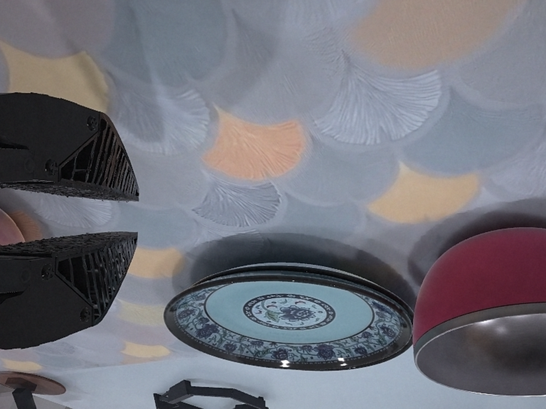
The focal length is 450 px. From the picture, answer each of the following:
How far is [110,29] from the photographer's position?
0.614ft

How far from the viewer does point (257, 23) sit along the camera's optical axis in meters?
0.18

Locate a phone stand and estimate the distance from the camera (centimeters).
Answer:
(13, 379), 60.3 centimeters

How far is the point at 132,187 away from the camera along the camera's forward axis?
0.613 ft

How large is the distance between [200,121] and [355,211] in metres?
0.10

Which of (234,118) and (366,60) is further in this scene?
(234,118)

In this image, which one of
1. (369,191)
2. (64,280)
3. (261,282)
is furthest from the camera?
(261,282)

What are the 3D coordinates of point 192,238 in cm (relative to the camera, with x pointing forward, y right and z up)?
(30.2, -5.3, -2.3)

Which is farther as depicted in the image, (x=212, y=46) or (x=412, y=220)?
(x=412, y=220)

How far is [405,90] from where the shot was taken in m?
0.19

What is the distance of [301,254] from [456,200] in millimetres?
107

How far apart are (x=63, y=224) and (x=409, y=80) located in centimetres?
23.7

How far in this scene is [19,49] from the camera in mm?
201

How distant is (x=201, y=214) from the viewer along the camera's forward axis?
279 millimetres

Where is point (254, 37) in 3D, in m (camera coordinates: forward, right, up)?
(0.180, -0.007, 0.066)

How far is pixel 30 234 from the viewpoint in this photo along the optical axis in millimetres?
323

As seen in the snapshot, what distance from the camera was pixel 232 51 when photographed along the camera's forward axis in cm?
18.7

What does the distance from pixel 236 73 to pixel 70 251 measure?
0.10m

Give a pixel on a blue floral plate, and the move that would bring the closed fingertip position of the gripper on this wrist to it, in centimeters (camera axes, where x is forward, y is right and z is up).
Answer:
(318, 318), offset (14.7, 9.8, -8.3)
